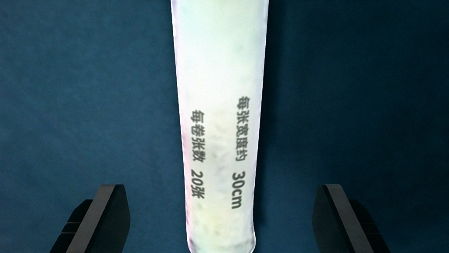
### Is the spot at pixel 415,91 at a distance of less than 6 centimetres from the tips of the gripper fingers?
no

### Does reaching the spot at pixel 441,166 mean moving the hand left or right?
right

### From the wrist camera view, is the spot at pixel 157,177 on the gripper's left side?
yes

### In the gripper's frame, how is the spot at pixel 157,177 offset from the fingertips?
left by 4.3 centimetres, then down by 5.2 centimetres, then forward by 7.9 centimetres

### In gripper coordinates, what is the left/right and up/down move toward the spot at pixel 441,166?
right by 14.4 centimetres, then down by 4.4 centimetres

